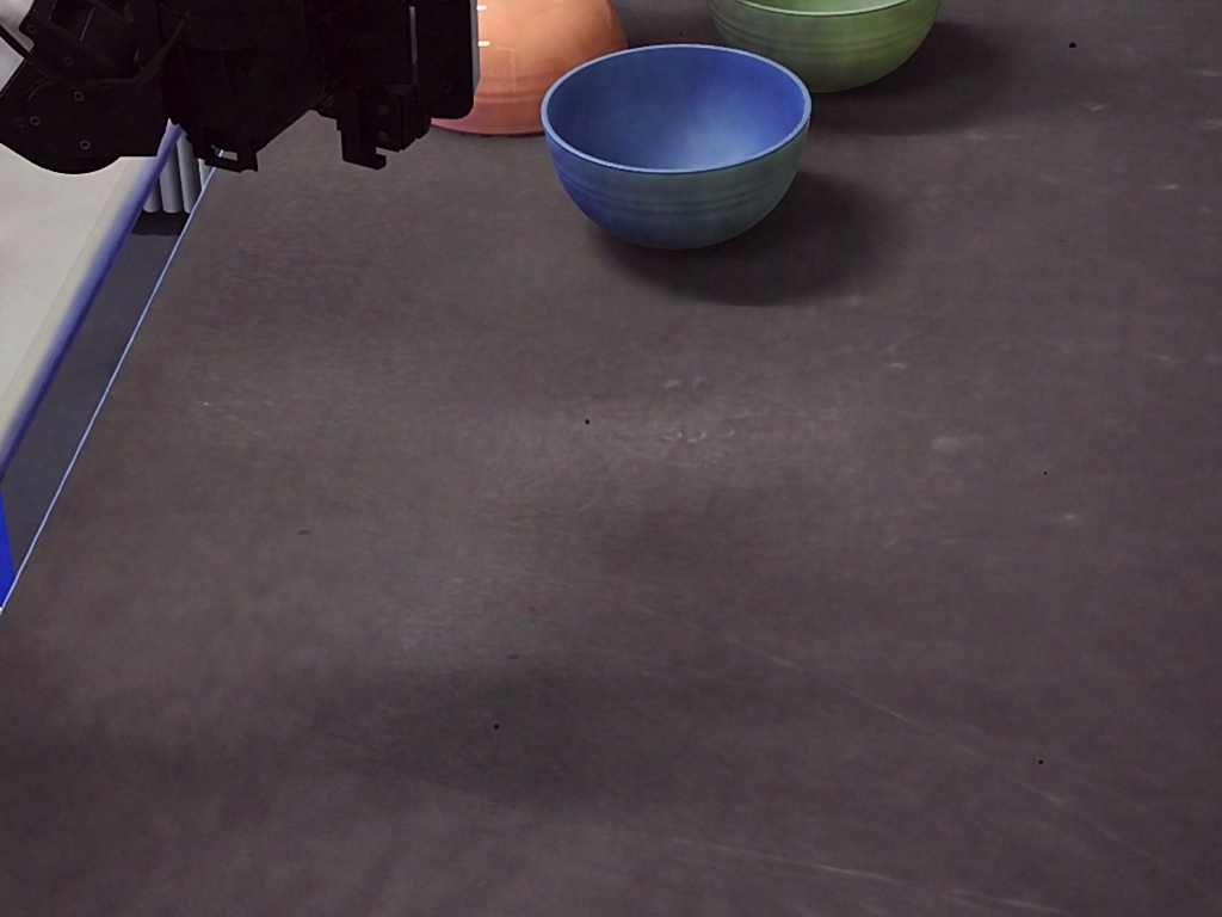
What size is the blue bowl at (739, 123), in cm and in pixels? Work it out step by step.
True size ≈ 13.8 cm
Edges: (548, 146), (804, 146)
Apparent size = 804 − 548 = 256 px
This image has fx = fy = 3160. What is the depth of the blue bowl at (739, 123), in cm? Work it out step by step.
Distance from the camera = focal length × true size ÷ apparent size = 3160 × 13.8 ÷ 256 = 170.3 cm
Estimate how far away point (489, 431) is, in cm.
160.0
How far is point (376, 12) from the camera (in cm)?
134.9
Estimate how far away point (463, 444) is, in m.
1.591
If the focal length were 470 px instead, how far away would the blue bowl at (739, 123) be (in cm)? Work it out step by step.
Distance from the camera = focal length × true size ÷ apparent size = 470 × 13.8 ÷ 256 = 25.3 cm
